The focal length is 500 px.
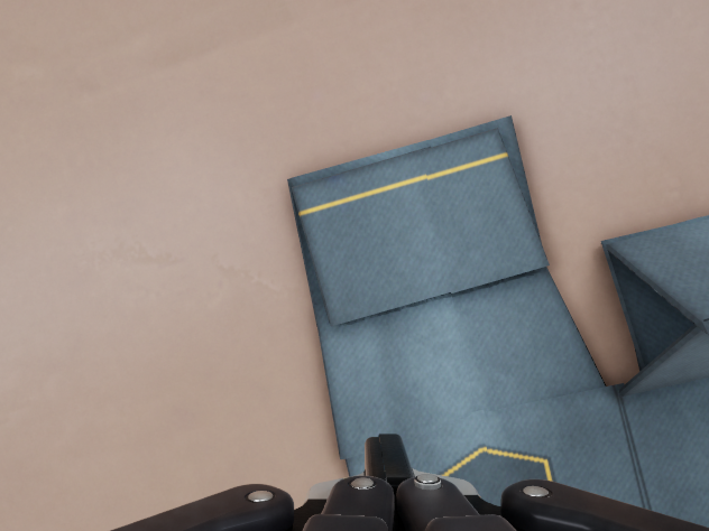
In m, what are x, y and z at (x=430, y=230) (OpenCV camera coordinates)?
(0.042, -0.019, 0.278)

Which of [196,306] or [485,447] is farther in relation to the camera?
[196,306]

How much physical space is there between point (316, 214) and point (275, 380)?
99mm

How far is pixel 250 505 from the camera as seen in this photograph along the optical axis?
0.271ft

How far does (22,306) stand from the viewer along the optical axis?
298 millimetres

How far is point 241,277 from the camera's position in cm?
29.4

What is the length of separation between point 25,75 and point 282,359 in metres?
0.232

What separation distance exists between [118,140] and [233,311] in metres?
0.125

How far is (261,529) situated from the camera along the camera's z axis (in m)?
0.080

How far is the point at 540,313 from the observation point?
0.919 ft

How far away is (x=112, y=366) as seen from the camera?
0.962ft

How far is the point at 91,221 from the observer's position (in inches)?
11.81

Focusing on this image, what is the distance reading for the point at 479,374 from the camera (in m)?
0.278

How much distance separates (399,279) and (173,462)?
0.170m

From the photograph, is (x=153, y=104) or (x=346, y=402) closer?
(x=346, y=402)

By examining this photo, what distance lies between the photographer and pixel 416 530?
3.01 inches

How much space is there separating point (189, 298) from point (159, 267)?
26 millimetres

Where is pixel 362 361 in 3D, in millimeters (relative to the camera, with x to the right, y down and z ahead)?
(5, 54, 279)

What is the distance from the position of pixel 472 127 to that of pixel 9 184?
277 millimetres

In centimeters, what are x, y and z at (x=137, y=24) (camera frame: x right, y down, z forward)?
(-13.1, -14.6, 30.7)

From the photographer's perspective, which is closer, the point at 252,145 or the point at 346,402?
the point at 346,402
